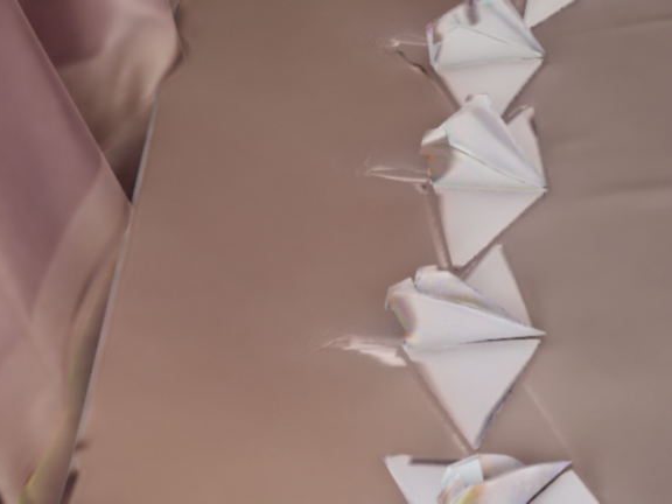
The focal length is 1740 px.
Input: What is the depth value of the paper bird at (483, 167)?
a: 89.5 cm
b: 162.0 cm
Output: a: 89.5 cm
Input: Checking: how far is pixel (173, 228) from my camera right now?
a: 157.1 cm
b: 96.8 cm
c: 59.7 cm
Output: b: 96.8 cm
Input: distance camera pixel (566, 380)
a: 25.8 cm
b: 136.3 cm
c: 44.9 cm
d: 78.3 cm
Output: d: 78.3 cm
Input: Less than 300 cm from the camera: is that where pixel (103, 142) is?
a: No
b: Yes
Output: b: Yes
